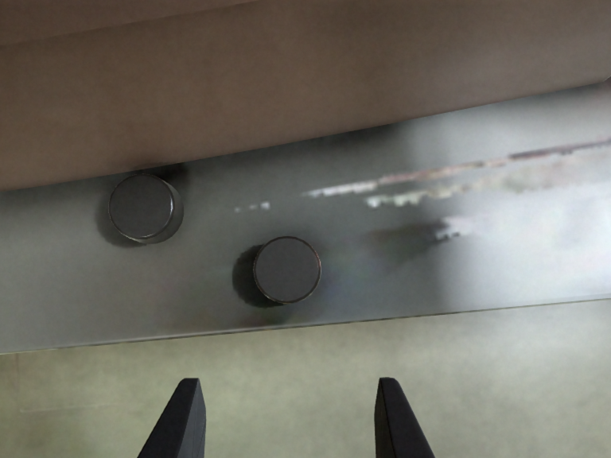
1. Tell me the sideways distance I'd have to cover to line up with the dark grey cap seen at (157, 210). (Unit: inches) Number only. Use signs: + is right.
-1.3
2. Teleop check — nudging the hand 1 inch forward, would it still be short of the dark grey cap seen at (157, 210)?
Yes
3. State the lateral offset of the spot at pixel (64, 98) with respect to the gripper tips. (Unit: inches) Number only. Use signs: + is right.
-1.5
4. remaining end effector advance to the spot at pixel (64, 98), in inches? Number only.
1.2
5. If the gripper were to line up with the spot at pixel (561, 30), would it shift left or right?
right
